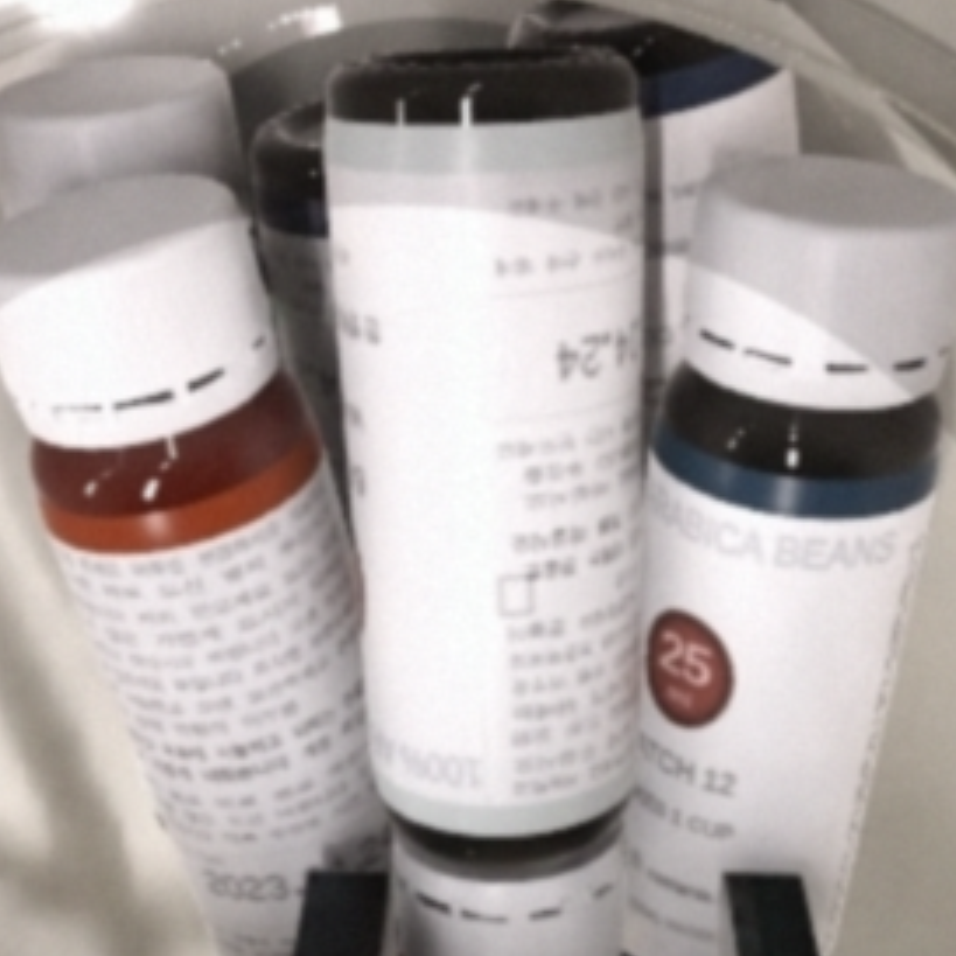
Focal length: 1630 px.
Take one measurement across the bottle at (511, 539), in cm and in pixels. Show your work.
True span ≈ 2.3 cm
Endpoints: (353, 539), (639, 539)
Span in the image = 639 - 353 = 286 px
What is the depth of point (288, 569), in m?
0.13
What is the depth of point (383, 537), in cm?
12.8
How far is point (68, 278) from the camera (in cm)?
11.6
